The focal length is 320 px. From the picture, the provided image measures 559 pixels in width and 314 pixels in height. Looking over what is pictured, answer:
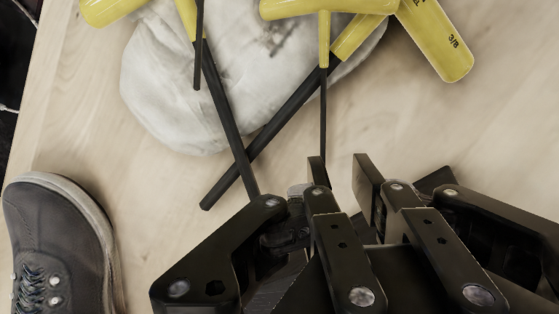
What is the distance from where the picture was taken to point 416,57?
0.205 m

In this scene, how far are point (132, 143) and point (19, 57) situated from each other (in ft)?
0.829

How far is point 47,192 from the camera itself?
244mm

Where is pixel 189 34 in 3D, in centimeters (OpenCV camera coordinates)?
(-5.5, -7.6, 19.7)

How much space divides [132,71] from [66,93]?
8.7 centimetres

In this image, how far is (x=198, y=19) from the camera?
0.514 ft

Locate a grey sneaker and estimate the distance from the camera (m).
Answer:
[50,208], 0.244 m

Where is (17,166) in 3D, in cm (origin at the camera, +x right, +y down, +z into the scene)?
(-23.6, 0.9, 28.7)

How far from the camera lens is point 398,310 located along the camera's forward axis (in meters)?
0.076

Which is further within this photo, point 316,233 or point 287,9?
point 287,9

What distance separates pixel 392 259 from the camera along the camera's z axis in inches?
3.64

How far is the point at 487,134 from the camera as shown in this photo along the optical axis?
210mm

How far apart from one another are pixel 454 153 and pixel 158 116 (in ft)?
0.669

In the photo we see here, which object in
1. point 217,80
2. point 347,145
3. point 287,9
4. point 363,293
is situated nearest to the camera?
point 363,293

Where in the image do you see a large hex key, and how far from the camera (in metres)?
(215, 90), 0.206 metres

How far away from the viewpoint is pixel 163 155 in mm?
258

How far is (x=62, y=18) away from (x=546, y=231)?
0.309m

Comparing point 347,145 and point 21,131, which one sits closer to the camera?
point 347,145

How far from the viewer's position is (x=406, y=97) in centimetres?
21.3
